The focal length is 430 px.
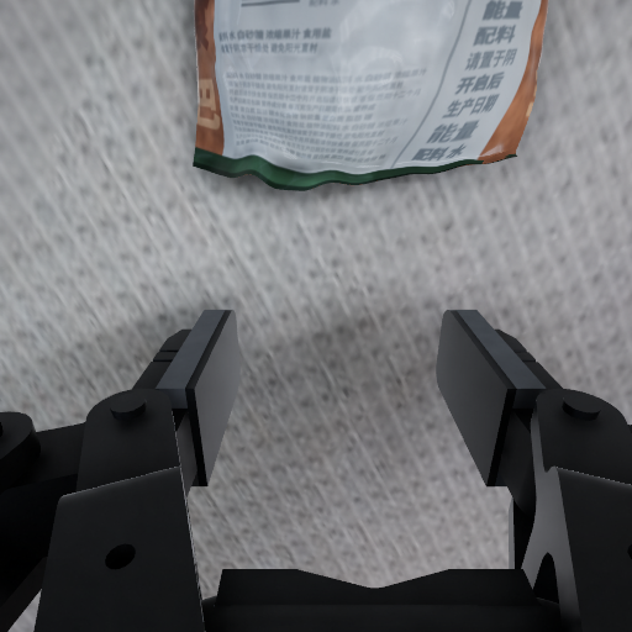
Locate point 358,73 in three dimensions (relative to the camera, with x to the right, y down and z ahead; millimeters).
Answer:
(10, -57, 102)

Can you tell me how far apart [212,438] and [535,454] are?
0.187 ft

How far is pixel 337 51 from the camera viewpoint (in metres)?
0.101

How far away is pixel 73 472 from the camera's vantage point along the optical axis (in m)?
0.061

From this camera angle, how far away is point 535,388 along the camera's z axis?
0.073 metres

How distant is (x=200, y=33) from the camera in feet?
0.374

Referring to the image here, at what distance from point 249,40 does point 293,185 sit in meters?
0.035

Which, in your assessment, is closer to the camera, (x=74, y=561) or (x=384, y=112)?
(x=74, y=561)

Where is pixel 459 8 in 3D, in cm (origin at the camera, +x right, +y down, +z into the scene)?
(3.3, -7.0, 9.9)

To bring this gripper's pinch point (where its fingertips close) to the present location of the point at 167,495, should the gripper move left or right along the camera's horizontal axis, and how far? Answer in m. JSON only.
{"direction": "left", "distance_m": 0.021}

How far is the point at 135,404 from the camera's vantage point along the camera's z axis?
0.065 meters

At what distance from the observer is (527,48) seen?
110 millimetres

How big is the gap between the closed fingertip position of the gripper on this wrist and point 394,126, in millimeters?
58

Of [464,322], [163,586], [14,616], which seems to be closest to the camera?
[163,586]

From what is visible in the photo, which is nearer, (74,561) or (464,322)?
(74,561)

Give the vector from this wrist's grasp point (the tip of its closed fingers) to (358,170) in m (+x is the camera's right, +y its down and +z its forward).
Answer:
(0.005, -0.047, 0.007)

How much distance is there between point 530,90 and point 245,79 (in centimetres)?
7.5

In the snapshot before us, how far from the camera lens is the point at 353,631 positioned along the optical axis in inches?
1.51

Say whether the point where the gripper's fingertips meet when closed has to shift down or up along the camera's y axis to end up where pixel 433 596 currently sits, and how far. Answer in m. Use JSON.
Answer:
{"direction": "down", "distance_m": 0.019}

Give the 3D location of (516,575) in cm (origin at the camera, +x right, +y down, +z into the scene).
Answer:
(2.0, 2.6, 4.4)

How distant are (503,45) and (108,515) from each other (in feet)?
0.412

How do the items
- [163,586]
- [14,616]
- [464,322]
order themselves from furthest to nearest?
[464,322]
[14,616]
[163,586]

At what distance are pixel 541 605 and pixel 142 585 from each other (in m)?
0.036

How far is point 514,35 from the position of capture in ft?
0.348

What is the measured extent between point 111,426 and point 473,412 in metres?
0.067

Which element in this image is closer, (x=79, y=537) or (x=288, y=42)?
(x=79, y=537)

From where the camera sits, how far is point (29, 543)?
0.063 meters
